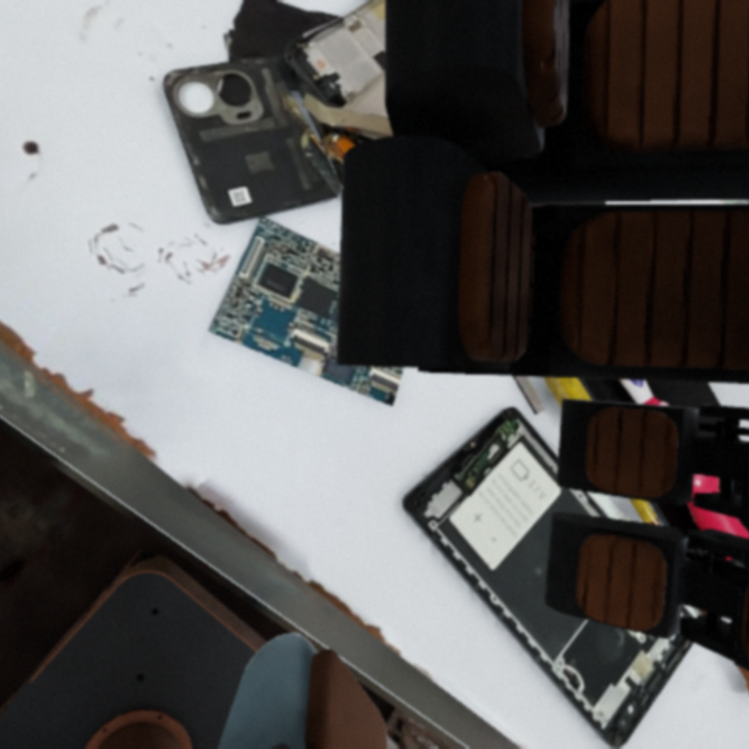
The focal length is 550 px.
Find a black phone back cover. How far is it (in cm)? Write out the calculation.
Location: (241, 152)
Edge pixels: (226, 62), (279, 213)
Apparent size = √((279 - 226)² + (213 - 62)²) = 160 px
True size ≈ 7.9 cm
Distance from the camera = focal length · true size / apparent size = 550 · 7.9 / 160 = 27.2 cm
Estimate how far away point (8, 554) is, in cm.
119.1
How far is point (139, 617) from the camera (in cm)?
98.2
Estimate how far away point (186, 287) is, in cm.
24.9
